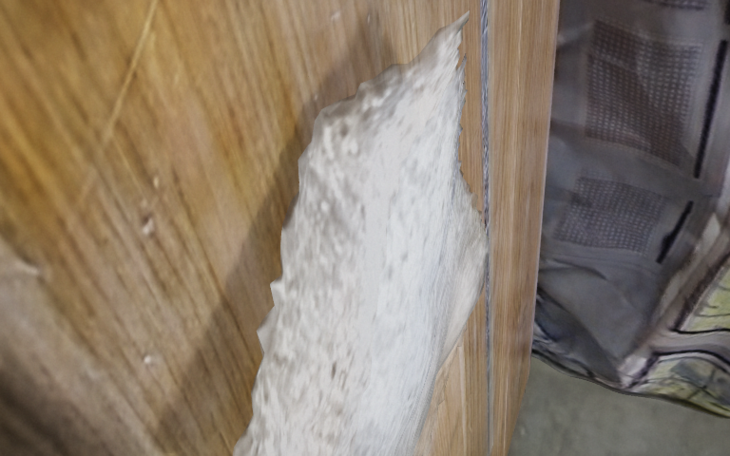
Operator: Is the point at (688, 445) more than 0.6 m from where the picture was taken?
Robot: yes
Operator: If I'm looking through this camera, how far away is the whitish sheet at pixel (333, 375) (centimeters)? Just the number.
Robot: 25.7
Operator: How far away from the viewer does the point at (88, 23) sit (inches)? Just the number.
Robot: 5.7
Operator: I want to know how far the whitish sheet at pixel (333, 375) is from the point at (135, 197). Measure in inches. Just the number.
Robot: 4.4
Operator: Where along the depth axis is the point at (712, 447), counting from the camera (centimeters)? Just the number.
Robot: 113.3
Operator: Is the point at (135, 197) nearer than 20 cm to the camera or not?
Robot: yes
